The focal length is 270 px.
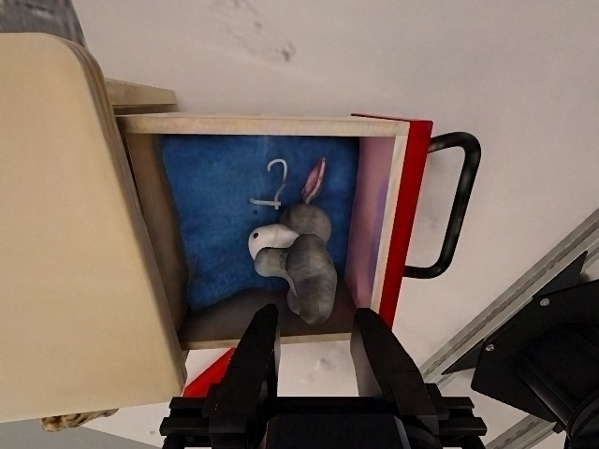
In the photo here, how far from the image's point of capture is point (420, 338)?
0.279 m

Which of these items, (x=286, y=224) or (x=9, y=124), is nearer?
(x=9, y=124)

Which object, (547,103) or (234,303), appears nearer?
(234,303)

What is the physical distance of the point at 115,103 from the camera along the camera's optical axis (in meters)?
0.102

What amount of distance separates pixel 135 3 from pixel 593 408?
0.417 meters

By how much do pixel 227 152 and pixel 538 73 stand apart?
21.9 centimetres

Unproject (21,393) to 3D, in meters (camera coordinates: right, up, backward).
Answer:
(-0.124, -0.076, -0.119)

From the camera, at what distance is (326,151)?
143mm

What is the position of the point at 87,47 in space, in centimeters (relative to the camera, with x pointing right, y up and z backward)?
(-12.3, 10.3, -15.5)

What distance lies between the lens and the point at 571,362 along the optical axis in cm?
23.0

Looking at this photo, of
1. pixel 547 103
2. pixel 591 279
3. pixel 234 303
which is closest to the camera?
pixel 234 303

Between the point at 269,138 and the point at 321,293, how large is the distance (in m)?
0.084

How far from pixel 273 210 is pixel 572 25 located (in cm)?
23.0

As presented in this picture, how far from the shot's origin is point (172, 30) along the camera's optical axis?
15.6 cm

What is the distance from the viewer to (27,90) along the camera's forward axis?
2.94 inches

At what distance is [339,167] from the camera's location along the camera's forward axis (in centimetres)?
14.7

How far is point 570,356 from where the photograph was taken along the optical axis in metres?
0.233

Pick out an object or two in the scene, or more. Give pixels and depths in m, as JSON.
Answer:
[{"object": "grey plush toy", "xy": [308, 275], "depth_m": 0.118}]
